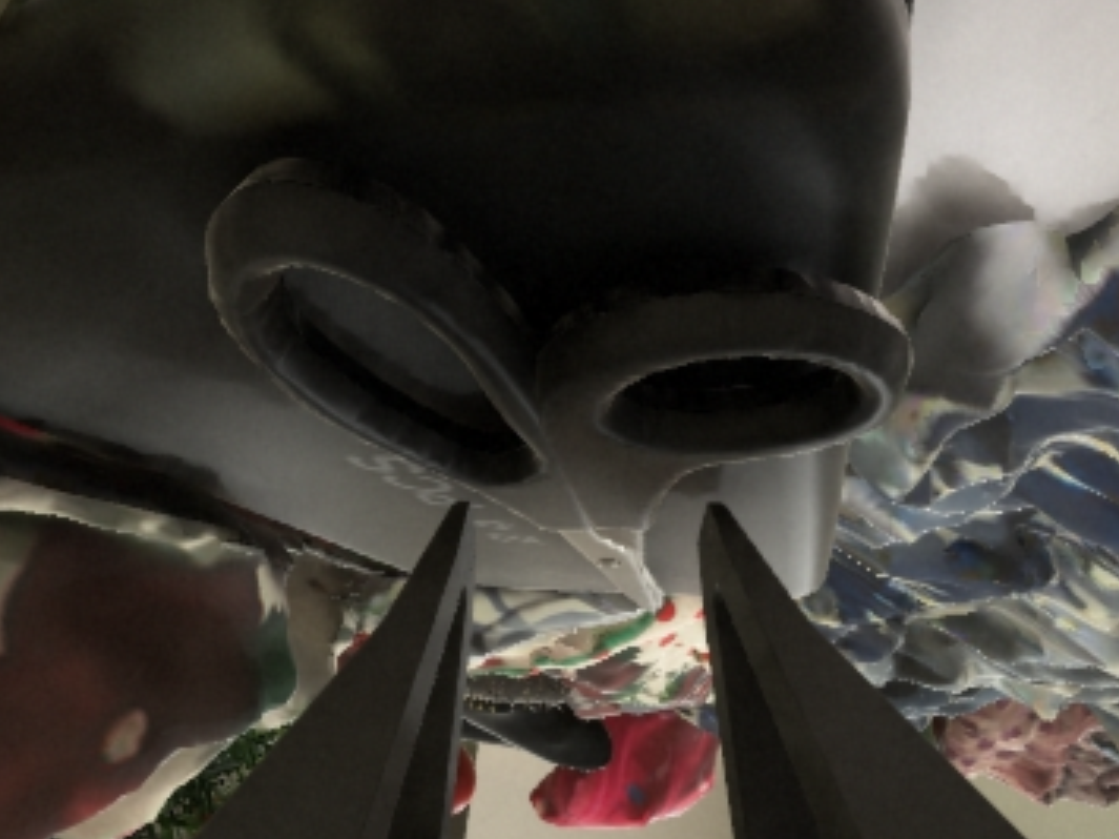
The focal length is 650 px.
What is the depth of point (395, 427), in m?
0.090
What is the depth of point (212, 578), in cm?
15.3
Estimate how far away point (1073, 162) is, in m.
0.105
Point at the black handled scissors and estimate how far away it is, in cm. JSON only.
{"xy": [572, 424], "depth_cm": 7.9}
